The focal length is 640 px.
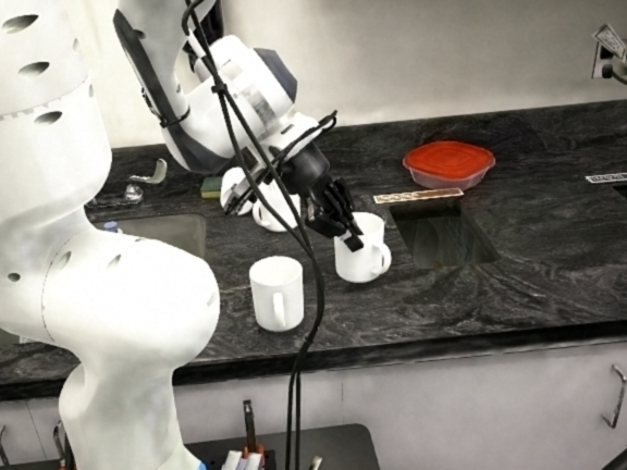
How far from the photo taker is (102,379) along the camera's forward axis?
53.3 centimetres

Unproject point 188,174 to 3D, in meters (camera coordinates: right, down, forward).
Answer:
(-0.275, -0.133, 1.401)

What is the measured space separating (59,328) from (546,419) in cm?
81.7

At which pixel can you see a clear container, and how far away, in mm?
[423,177], 1332 mm

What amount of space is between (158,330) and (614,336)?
28.68 inches

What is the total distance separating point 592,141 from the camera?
147.8cm

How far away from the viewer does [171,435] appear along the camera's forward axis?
2.102ft

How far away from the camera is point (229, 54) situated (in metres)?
0.815

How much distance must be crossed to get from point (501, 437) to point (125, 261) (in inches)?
30.64

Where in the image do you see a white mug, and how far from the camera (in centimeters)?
(281,311), 89.0 centimeters

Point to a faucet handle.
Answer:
(158,173)

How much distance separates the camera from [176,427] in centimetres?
65.6

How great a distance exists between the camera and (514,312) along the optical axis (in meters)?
0.969

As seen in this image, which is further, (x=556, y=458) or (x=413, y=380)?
(x=556, y=458)

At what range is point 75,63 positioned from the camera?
442mm

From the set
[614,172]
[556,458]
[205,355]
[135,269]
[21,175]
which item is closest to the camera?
[21,175]

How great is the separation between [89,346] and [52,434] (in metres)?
0.531

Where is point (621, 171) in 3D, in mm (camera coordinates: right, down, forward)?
(635, -132, 1370)

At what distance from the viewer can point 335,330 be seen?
95.0 centimetres

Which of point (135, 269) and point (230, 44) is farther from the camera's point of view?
point (230, 44)
